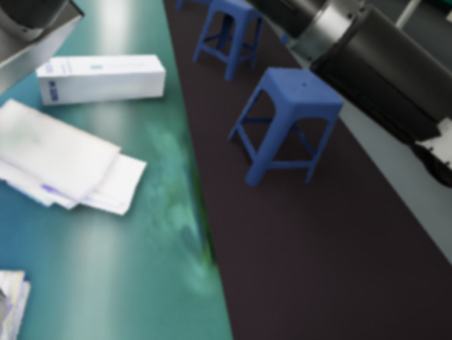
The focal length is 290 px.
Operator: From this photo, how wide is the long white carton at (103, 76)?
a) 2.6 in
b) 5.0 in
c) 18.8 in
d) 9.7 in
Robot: a) 2.6 in
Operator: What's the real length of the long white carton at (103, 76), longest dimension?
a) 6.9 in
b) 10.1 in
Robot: a) 6.9 in
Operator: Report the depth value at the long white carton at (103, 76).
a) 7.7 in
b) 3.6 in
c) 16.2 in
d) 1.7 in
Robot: c) 16.2 in
